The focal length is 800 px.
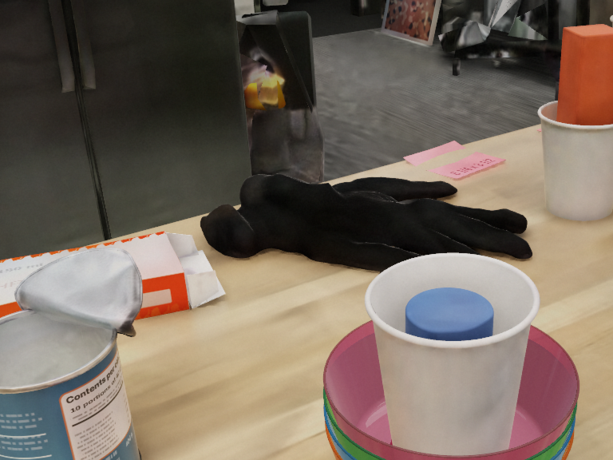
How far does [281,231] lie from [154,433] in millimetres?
241

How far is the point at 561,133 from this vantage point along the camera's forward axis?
0.653 meters

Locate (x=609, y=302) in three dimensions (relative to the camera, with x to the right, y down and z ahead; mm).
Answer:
(215, 51, 562)

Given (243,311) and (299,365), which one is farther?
(243,311)

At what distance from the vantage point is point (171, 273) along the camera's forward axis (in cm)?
57.9

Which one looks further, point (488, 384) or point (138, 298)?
point (138, 298)

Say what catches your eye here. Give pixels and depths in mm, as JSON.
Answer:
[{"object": "orange block", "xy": [590, 88], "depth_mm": 644}, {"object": "pink paper note", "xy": [476, 160], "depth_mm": 827}, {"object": "black glove", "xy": [276, 205], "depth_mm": 690}]

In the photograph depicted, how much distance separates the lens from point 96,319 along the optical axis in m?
0.410

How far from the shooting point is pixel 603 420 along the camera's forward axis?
1.474 ft

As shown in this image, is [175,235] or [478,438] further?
[175,235]

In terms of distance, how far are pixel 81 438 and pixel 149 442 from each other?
0.076m

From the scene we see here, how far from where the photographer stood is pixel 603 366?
49.5cm

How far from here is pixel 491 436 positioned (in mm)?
357

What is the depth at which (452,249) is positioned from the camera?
2.039 ft

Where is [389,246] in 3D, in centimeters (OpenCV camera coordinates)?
(6.6, 1.3, 63.5)

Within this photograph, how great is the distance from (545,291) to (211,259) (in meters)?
0.267

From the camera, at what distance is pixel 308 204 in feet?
2.239

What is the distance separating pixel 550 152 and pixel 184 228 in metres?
0.326
